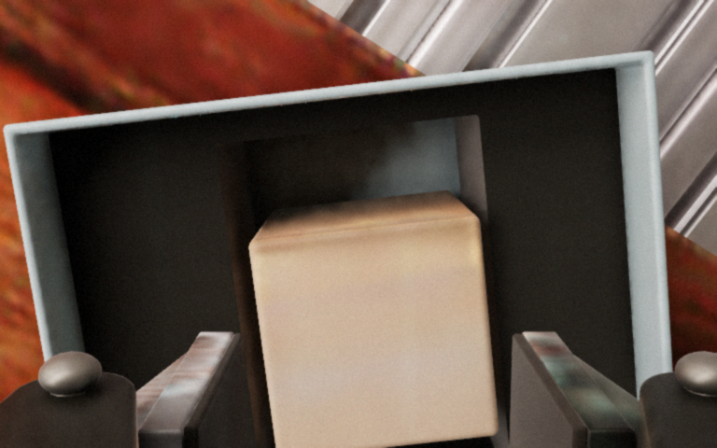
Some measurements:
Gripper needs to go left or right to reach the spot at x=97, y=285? Left
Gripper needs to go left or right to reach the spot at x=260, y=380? Left
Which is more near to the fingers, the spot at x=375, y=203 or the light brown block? The light brown block
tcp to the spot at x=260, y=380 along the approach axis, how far 10 cm
